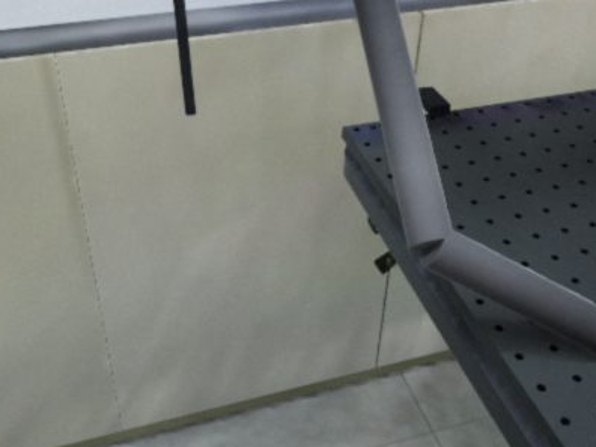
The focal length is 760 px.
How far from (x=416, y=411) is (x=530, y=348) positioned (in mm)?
980

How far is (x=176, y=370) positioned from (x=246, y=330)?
13.1 cm

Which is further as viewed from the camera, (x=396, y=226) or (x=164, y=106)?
(x=164, y=106)

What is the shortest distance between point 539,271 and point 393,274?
2.416 ft

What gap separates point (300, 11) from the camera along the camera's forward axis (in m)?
0.943

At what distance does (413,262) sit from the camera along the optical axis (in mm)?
569

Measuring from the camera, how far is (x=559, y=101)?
0.732m

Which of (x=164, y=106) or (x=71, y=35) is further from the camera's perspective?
(x=164, y=106)

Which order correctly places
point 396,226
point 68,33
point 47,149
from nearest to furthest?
1. point 396,226
2. point 68,33
3. point 47,149

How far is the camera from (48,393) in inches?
47.00

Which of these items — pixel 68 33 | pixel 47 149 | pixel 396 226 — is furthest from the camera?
pixel 47 149

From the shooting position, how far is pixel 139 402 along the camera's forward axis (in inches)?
50.17

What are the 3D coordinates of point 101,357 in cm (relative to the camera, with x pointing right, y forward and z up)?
(-30.2, 118.2, -20.4)

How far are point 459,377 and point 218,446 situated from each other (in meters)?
0.481

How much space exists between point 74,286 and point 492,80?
0.664 m

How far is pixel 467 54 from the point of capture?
1043 mm

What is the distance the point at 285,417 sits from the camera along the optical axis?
1.412 metres

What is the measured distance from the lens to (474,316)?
50.9 centimetres

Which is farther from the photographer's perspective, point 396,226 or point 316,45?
point 316,45

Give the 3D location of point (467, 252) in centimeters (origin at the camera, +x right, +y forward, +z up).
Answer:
(9.9, 44.6, -1.6)

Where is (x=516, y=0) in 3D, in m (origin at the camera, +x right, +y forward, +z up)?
(0.299, 1.025, 0.305)

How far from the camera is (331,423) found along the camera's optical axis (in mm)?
1405

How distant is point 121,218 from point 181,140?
14.2cm
